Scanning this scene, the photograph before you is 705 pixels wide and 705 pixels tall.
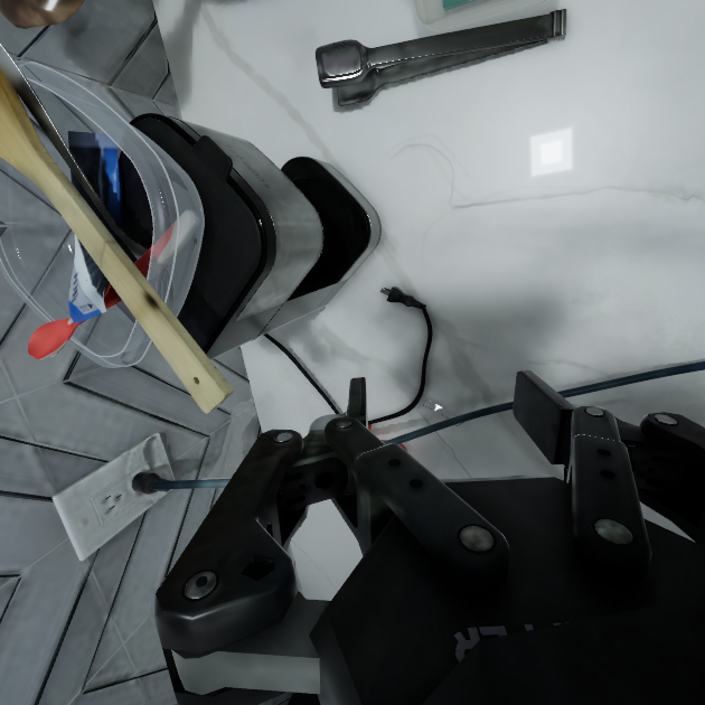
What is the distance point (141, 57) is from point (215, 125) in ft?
0.346

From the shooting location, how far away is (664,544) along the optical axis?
7.3 centimetres

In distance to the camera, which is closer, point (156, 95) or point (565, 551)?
point (565, 551)

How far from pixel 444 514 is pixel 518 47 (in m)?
0.466

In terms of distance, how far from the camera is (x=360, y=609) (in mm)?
66

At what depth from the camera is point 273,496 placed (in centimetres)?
9.6

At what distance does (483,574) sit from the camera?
6.4 cm

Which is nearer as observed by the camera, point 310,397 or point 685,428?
point 685,428

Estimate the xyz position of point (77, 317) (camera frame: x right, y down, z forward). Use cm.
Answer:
(-18.9, -2.5, 27.5)

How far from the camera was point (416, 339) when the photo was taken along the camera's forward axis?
0.510 m

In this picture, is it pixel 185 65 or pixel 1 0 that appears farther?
pixel 185 65

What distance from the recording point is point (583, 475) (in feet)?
0.272

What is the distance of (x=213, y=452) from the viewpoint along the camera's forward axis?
570mm

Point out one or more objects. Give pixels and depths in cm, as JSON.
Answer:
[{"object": "red spoon", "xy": [52, 337], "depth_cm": 29.4}, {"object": "wooden spatula", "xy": [10, 122], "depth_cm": 23.3}, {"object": "steel fork", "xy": [22, 91], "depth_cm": 23.2}, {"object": "clear lunchbox", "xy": [153, 165], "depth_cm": 21.1}, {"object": "black power cord", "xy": [411, 301], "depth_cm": 48.2}, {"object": "silver utensil", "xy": [340, 59], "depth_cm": 36.9}]

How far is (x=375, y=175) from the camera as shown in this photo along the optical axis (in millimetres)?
461

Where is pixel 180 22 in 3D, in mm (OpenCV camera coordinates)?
(-218, -424, 492)

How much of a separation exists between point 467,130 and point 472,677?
476mm

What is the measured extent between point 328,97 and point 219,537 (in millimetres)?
507
